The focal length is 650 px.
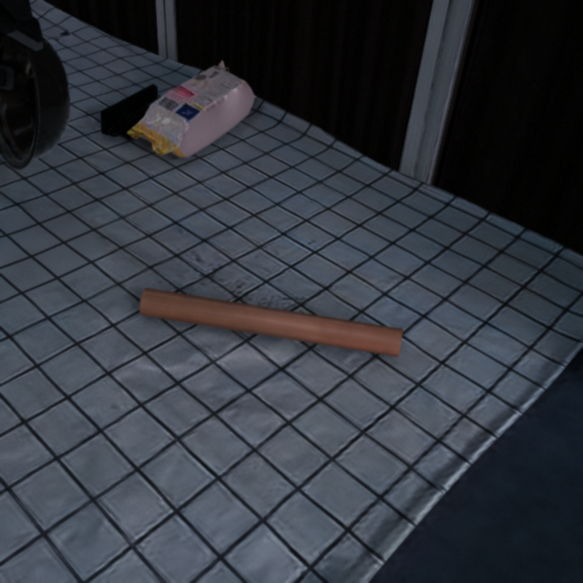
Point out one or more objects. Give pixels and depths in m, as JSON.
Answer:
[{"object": "brown wooden stick", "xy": [219, 311], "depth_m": 0.590}]

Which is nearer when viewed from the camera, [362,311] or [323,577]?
[323,577]

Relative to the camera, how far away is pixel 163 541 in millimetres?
444

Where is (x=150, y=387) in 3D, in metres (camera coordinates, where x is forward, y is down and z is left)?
(0.548, 0.081, 0.118)

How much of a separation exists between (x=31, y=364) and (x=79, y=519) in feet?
0.532

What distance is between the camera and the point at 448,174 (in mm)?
912

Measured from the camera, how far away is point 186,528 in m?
0.453

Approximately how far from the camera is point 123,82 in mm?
1012

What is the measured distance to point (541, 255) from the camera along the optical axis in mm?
723

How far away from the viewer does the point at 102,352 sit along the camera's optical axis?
57.4 cm

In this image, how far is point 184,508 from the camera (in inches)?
18.30

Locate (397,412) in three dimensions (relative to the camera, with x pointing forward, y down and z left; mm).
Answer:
(545, 101, -89)

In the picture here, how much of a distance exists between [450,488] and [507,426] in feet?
0.277

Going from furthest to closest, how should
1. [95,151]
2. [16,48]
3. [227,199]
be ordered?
[95,151] > [227,199] > [16,48]

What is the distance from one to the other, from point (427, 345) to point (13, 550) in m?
0.379

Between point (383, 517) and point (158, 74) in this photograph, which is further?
point (158, 74)

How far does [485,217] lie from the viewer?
2.537ft

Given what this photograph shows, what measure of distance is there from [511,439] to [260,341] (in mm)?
231
